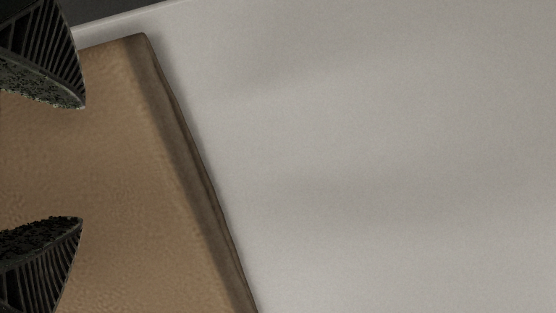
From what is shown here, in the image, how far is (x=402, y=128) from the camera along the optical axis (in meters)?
0.232

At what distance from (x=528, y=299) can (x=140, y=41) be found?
20.4cm

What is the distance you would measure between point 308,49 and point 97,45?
90 millimetres

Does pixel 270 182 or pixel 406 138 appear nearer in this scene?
pixel 406 138

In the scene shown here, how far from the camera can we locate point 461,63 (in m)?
0.217

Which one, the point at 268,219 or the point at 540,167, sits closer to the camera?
the point at 540,167

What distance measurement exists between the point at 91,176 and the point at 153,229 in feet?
0.127

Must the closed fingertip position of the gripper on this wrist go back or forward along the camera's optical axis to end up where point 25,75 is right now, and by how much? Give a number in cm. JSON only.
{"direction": "back", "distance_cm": 4.7}

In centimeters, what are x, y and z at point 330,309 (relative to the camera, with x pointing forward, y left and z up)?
(27.6, -2.6, -7.5)

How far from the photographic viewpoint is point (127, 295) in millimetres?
292

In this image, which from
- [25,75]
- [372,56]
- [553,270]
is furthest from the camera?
[553,270]

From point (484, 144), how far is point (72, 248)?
162mm

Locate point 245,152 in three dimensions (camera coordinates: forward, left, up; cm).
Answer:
(25.1, 1.4, 0.2)

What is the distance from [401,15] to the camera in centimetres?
21.5

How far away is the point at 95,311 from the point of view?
30.1cm

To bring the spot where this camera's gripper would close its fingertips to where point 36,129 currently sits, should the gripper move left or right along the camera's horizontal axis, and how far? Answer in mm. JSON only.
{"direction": "left", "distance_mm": 38}

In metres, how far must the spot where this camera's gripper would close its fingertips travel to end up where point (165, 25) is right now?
0.072

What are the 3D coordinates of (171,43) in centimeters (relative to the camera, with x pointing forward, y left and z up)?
(23.8, 4.5, 4.8)

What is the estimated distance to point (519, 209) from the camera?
236 millimetres

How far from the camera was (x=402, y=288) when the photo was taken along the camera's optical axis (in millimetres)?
263

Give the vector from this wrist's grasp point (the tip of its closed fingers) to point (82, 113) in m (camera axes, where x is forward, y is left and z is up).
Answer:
(0.052, 0.014, 0.022)

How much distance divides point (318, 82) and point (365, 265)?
0.295 feet

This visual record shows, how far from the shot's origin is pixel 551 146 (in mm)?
223

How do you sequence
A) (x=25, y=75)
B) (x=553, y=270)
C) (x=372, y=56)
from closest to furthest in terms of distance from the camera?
(x=25, y=75), (x=372, y=56), (x=553, y=270)

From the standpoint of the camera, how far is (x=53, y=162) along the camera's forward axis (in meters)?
0.267

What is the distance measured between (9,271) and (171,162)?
11.7 cm
